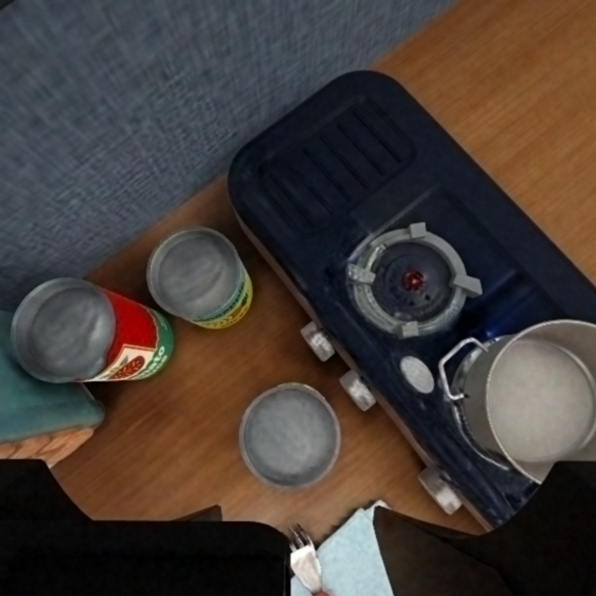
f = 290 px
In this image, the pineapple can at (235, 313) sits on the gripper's left.
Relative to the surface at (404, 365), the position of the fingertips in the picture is lower.
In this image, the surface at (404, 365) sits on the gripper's right.
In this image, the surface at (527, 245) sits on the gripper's right.
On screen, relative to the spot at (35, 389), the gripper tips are lower.
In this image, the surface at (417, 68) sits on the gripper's right.
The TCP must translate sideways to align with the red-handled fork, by 1.0 centimetres to the right.
